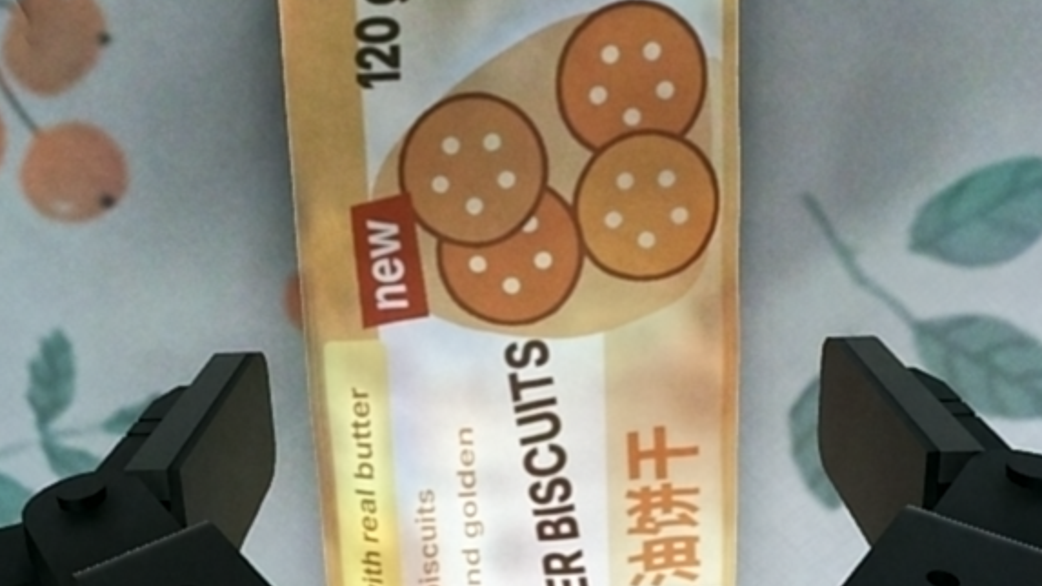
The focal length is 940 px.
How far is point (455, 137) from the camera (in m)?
0.153
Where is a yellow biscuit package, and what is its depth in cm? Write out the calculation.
Location: (562, 353)
Endpoints: (300, 288), (738, 258)
Span in pixels = sqrt((738 - 300)^2 + (288 - 258)^2) = 439 px
Actual span ≈ 7.6 cm
Depth = focal length * actual span / span in pixels = 940 * 7.6 / 439 = 16.3 cm
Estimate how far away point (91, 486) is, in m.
0.100
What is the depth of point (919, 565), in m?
0.077
